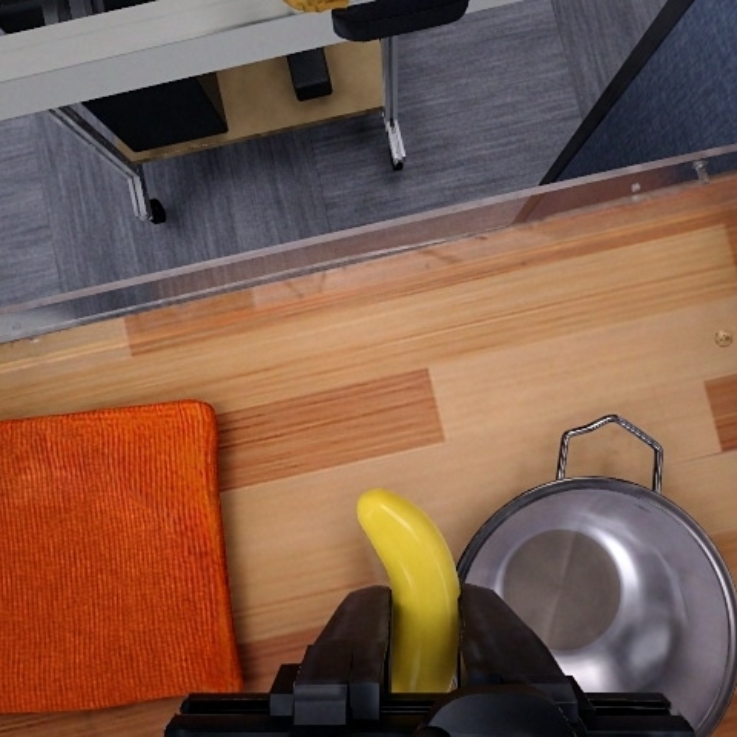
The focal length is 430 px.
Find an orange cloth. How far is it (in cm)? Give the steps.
Pixel: (106, 525)
Endpoints: (73, 413), (103, 707)
Apparent span = √((103 − 73)² + (707 − 413)²) = 296 px
True span ≈ 11.2 cm
Distance from the camera = focal length × true span ÷ apparent span = 430 × 11.2 ÷ 296 = 16.3 cm
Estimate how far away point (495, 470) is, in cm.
17.5
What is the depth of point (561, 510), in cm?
16.9
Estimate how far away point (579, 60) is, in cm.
81.0
